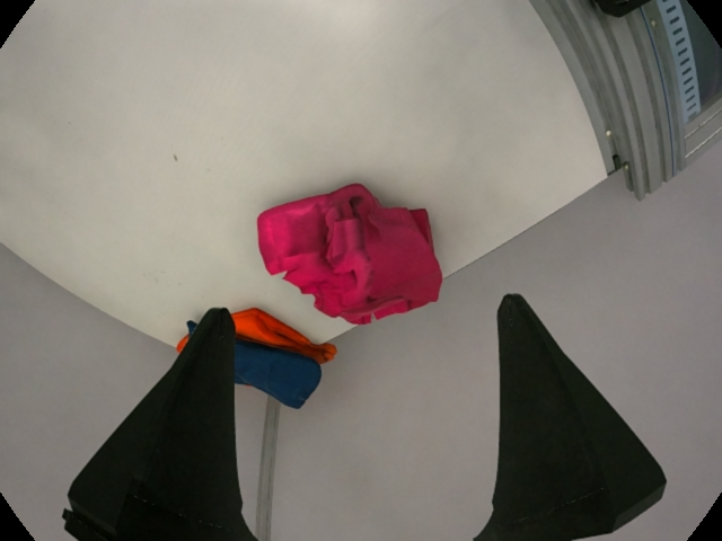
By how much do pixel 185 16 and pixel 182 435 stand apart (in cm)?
23.2

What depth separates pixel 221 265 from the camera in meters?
0.308

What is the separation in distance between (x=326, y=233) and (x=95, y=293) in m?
0.462

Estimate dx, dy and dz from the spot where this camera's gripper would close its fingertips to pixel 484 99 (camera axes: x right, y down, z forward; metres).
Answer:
(0.087, -0.142, 0.078)

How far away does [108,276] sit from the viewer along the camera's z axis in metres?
0.326

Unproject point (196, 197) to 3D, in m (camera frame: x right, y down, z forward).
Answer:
(-0.152, -0.068, 0.236)

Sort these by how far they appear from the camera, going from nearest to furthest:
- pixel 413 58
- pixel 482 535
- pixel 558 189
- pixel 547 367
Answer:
pixel 547 367 < pixel 482 535 < pixel 413 58 < pixel 558 189

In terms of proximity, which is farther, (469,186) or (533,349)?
(469,186)

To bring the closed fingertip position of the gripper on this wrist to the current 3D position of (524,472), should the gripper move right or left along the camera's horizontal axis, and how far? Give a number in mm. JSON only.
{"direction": "right", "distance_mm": 49}

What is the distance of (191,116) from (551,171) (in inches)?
11.95

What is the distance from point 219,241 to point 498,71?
294 mm

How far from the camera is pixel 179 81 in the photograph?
0.503 ft

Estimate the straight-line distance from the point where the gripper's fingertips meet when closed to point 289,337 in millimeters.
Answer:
345

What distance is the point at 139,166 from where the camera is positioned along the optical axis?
0.203 meters

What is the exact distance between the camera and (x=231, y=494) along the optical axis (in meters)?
0.076

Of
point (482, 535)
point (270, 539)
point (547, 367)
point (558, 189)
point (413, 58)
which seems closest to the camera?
point (547, 367)

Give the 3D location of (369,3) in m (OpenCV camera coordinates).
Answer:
(0.005, -0.162, 0.125)

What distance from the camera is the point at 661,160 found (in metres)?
0.179

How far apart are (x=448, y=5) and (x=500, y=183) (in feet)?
0.498

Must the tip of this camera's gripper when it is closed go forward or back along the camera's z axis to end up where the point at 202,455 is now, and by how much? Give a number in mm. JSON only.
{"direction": "back", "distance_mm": 29}

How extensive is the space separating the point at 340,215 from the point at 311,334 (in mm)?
241

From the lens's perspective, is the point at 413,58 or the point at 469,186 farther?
the point at 469,186

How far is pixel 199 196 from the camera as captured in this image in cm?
23.5

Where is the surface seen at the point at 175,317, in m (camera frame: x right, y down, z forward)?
(-0.301, 0.076, 0.403)

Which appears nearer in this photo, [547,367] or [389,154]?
[547,367]

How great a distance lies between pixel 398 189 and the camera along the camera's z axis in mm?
236

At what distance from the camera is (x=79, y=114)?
0.488ft
